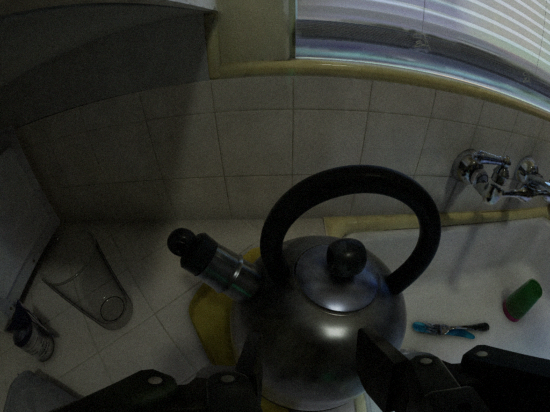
1. Work out how much the end effector should move sideways and vertically to point at the faucet lever near x=480, y=156. Reply in plain English.
Aiming the tool tip at the faucet lever near x=480, y=156 without moving forward requires 27.7 cm to the right and 15.6 cm up.
2. In the wrist-mounted camera's picture, how far above or below the tool's aim does the small container near x=29, y=337 appear? Reply in plain English.
In the gripper's frame, the small container near x=29, y=337 sits relative to its pointing line, up or down, at 10.5 cm down.
3. Work out how much the end effector should move sideways and vertically to point at the faucet near x=496, y=193. Reply in plain English.
For a straight-on approach to the faucet near x=496, y=193, shift the end effector 33.7 cm to the right and 10.8 cm up.
4. How far does the hand need to go straight ahead to be even with the clear glass container near x=90, y=271? Reply in plain English.
To be level with the clear glass container near x=90, y=271, the gripper must still advance 11.9 cm.
5. The clear glass container near x=90, y=271 — how much sideways and how much up or down to line up? Reply in plain English.
The gripper is lined up with the clear glass container near x=90, y=271 once it moves 21.5 cm to the left and 0.8 cm up.
